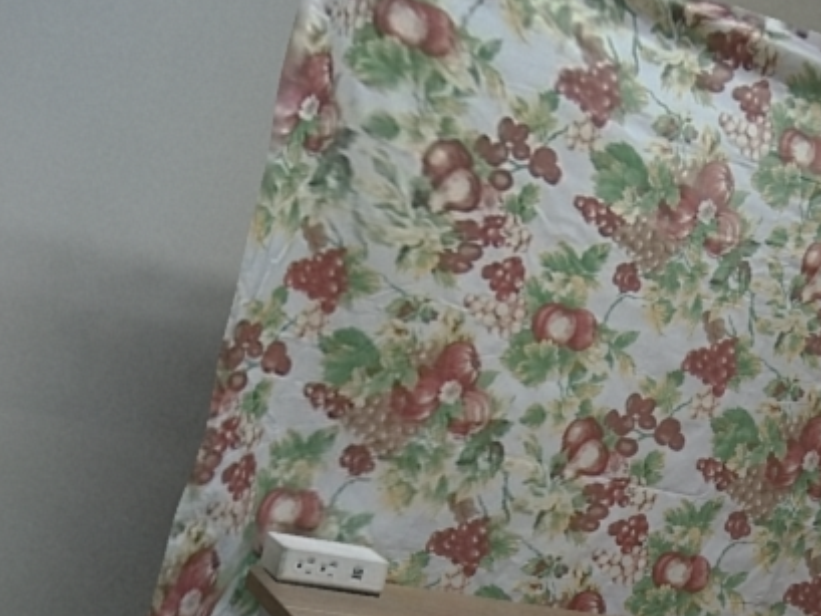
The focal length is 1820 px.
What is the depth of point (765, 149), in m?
2.474
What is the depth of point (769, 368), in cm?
258.2
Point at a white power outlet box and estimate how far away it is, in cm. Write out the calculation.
Pixel: (290, 562)
Opposite edges: (263, 555), (387, 574)
Apparent size = √((387 - 263)² + (574 - 555)²) = 125 px
True size ≈ 15.7 cm
Depth = focal length × true size / apparent size = 1820 × 15.7 / 125 = 228.6 cm
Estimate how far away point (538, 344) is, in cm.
238.7
